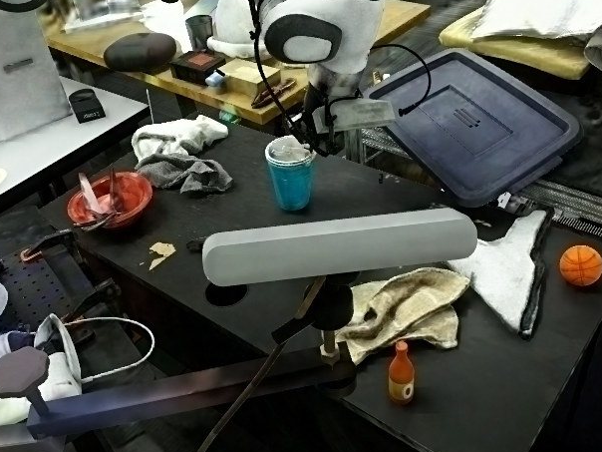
The blue cup at (296,189) appears at a camera distance of 1.14 m.
For the spot at pixel (25,25) versus the white cloth at (516,275), closer to the camera is the white cloth at (516,275).
The white cloth at (516,275) and the blue cup at (296,189) sit about 0.41 m from each other.
Relative to the camera, the dark case at (121,57) sits at a depth of 1.69 m.
The red bowl at (134,201) has a depth from the camera of 1.23 m.
The nearer to the camera, of the spot at pixel (276,445) and the spot at pixel (497,400), is the spot at pixel (497,400).
Looking through the camera, the spot at pixel (585,192) is about 1.05 m away.
